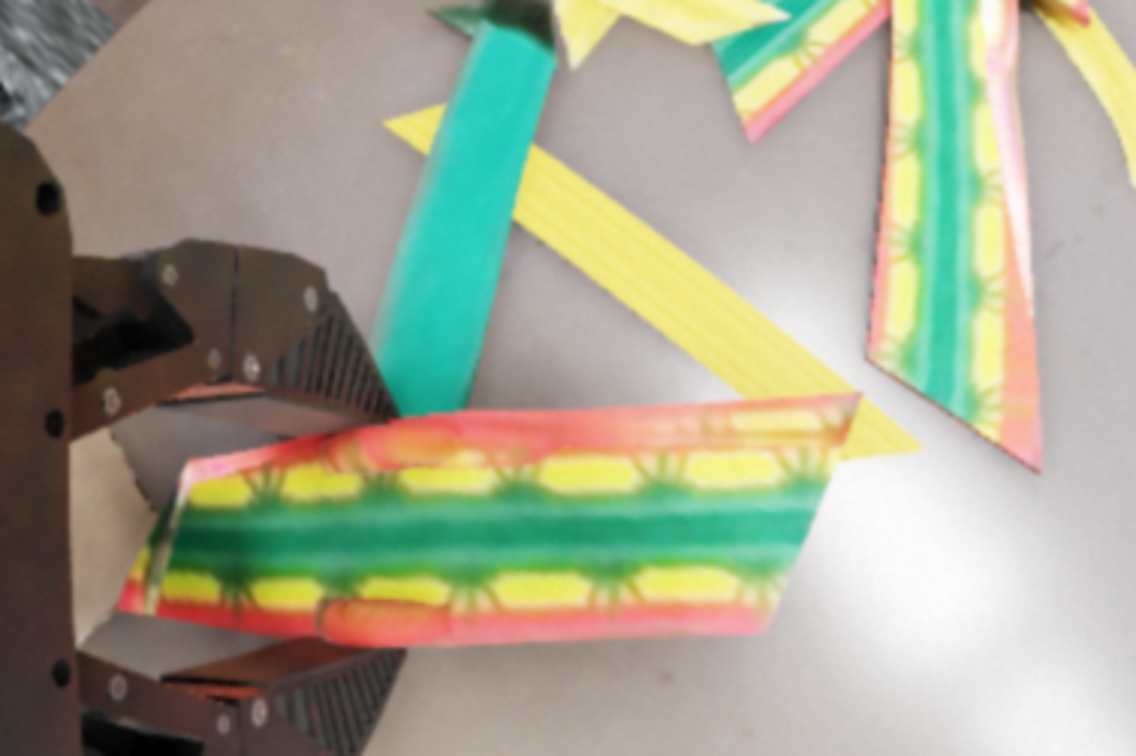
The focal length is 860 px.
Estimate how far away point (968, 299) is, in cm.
22.5
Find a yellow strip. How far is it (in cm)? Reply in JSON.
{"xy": [784, 365], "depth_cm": 23.2}
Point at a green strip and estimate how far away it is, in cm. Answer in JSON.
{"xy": [450, 305], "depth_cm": 24.3}
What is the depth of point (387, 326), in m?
0.246
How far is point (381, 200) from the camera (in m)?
0.251
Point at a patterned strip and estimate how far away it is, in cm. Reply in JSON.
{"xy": [712, 516], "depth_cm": 19.5}
